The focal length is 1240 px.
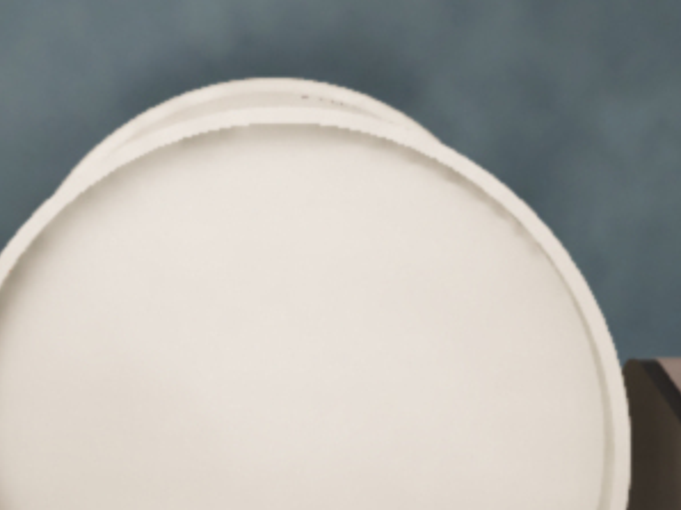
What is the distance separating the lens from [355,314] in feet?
0.320

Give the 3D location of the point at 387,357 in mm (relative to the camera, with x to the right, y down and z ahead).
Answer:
(4, 8, 98)

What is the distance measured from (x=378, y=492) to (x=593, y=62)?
0.360 ft

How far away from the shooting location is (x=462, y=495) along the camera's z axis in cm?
9.9

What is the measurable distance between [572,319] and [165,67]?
10.3 cm

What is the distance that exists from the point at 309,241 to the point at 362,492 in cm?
2.0

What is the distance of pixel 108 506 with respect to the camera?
0.317ft

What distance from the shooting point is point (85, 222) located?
0.096 m

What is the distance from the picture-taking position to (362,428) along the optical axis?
98mm

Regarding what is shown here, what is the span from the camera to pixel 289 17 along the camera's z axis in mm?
187

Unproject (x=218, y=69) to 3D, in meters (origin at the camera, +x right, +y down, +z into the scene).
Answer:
(-0.019, -0.028, 0.186)

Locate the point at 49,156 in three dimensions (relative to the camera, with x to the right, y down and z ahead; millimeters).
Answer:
(-44, -15, 185)

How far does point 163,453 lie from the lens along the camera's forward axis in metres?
0.097

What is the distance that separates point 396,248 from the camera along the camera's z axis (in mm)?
98

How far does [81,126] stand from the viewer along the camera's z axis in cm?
18.5
